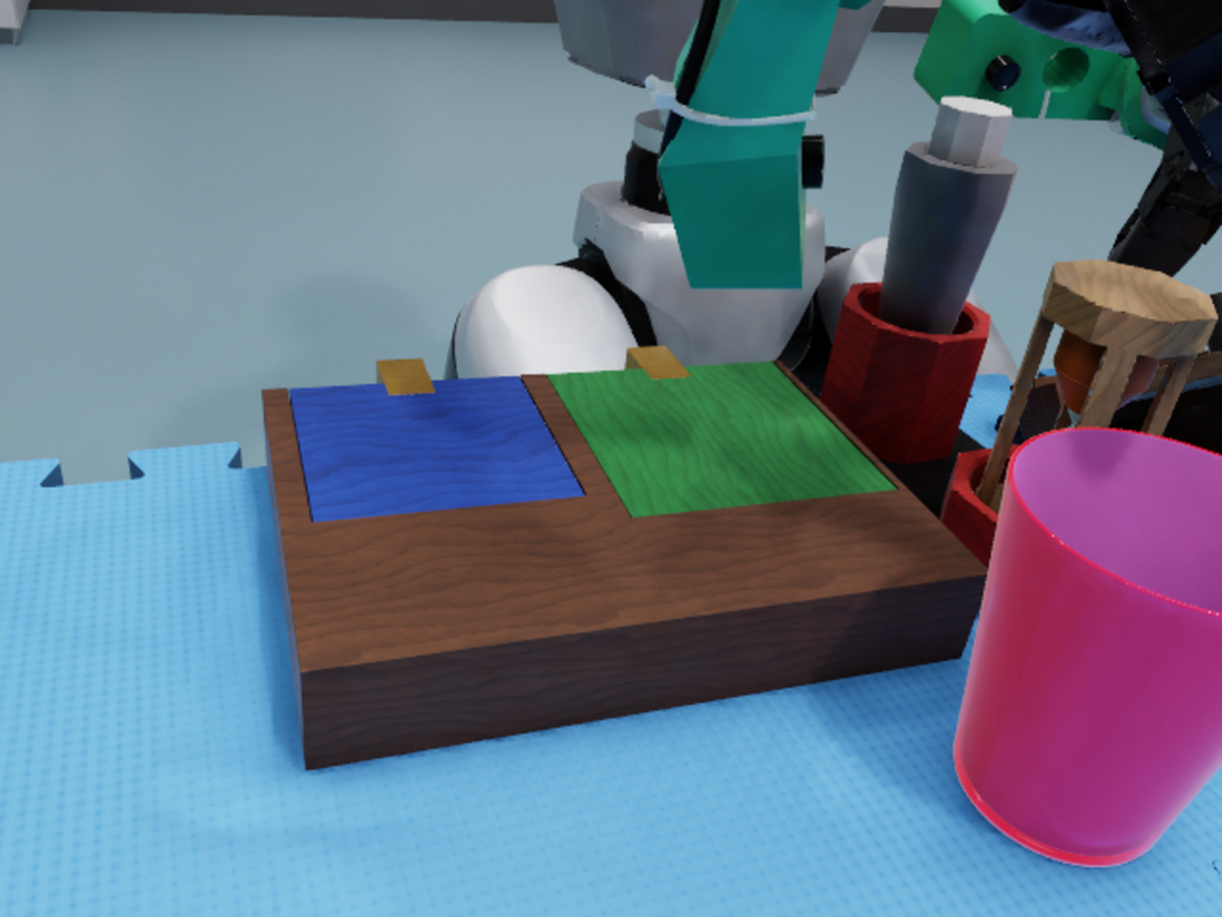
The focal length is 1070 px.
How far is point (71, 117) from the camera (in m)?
1.916
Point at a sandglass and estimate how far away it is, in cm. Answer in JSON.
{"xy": [1137, 329], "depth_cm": 29.1}
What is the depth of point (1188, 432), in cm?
42.8
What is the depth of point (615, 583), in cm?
27.7
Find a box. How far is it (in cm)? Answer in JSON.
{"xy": [516, 587], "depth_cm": 27.1}
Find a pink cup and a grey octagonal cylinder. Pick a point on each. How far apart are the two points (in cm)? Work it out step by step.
Pink cup: at (1123, 616), depth ≈ 21.0 cm
Grey octagonal cylinder: at (967, 121), depth ≈ 34.5 cm
Gap across the image ≈ 14.1 cm
Depth gap = 34.5 - 21.0 = 13.5 cm
Distance = √(gap across the image² + depth gap²) = √(14.1² + 13.5²) = 19.5 cm
